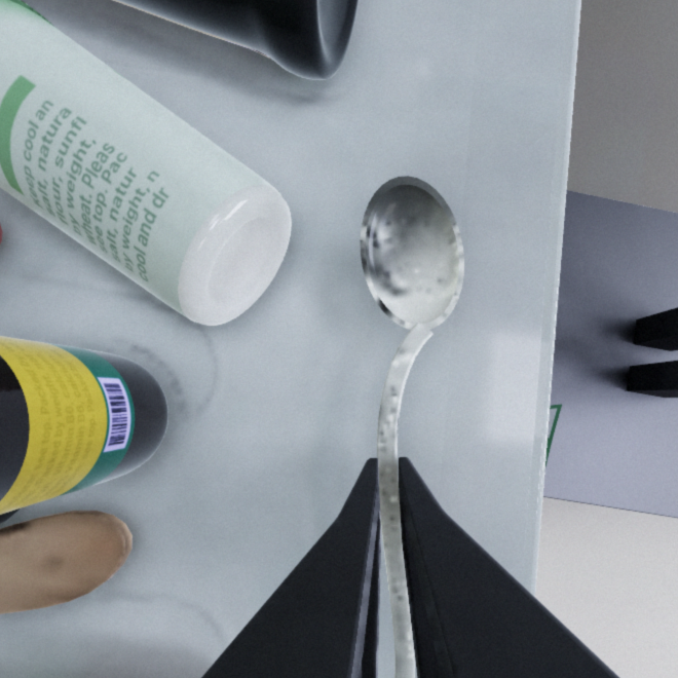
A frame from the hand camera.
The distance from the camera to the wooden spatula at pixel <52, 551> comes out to 144 mm.
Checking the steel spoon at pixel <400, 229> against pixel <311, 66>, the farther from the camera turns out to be pixel <311, 66>.
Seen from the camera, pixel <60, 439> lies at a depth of 102 mm.
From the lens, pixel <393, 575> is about 97 mm away.
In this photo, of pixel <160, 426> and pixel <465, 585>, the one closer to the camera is pixel <465, 585>.
